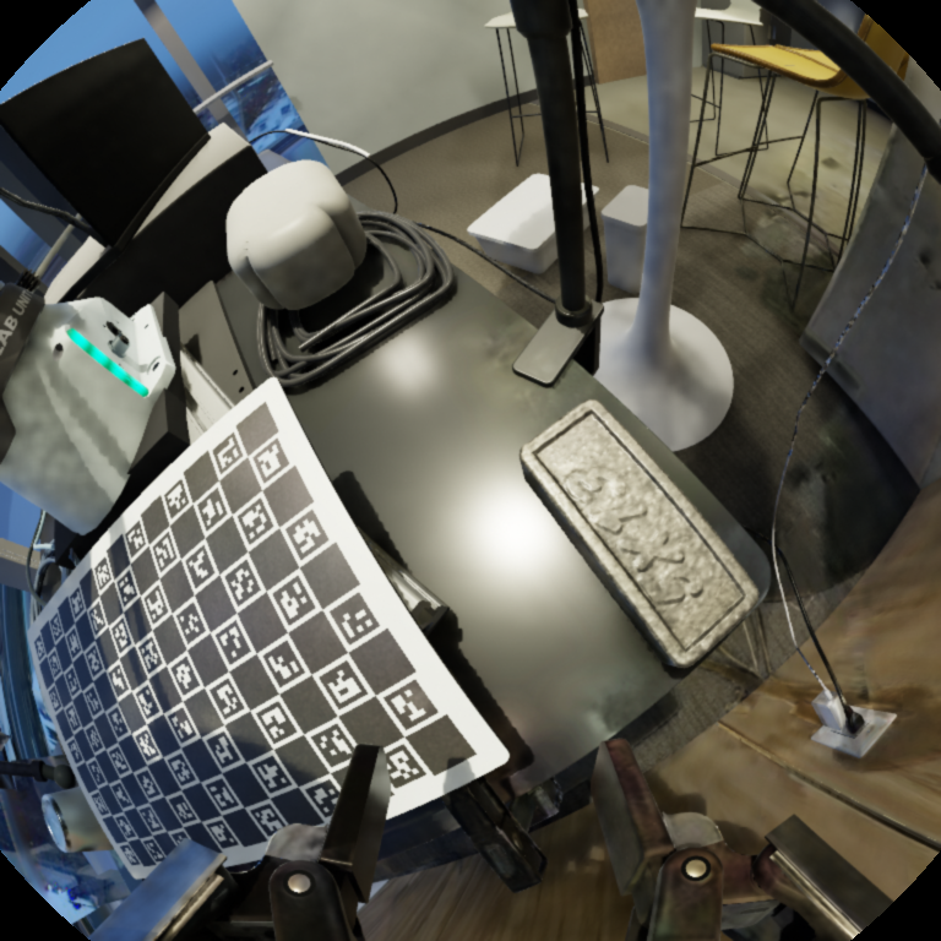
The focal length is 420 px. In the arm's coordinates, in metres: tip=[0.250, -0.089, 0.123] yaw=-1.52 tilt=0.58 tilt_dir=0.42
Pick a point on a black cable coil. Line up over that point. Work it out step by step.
Black cable coil: pixel (428, 260)
Spot straight below the gripper: (526, 704)
Offset right in the image ≈ -0.057 m
Offset up in the image ≈ 0.292 m
Image right, in the arm's axes = (cos(yaw), sin(yaw)) = (cos(-1.52), sin(-1.52)) = (0.051, -0.999)
Image up, in the arm's axes = (-sin(yaw), cos(yaw)) = (0.999, 0.051)
Move = offset right × image right + offset up × image up = -0.057 × (0.051, -0.999) + 0.292 × (0.999, 0.051) = (0.289, 0.072) m
New position = tip + move = (0.250, -0.089) + (0.289, 0.072) = (0.539, -0.017) m
Distance to move = √(0.289² + 0.072²) = 0.298 m
Lined up before moving (within 0.02 m)? 0.298 ≥ 0.02, so no
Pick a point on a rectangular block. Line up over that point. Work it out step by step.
Rectangular block: pixel (662, 542)
Spot straight below the gripper: (526, 704)
Offset right in the image ≈ 0.065 m
Offset up in the image ≈ 0.071 m
Image right, in the arm's axes = (cos(yaw), sin(yaw)) = (cos(-1.52), sin(-1.52)) = (0.051, -0.999)
Image up, in the arm's axes = (-sin(yaw), cos(yaw)) = (0.999, 0.051)
Move = offset right × image right + offset up × image up = 0.065 × (0.051, -0.999) + 0.071 × (0.999, 0.051) = (0.074, -0.061) m
New position = tip + move = (0.250, -0.089) + (0.074, -0.061) = (0.324, -0.150) m
Distance to move = √(0.074² + (-0.061)²) = 0.096 m
Lined up before moving (within 0.02 m)? 0.096 ≥ 0.02, so no
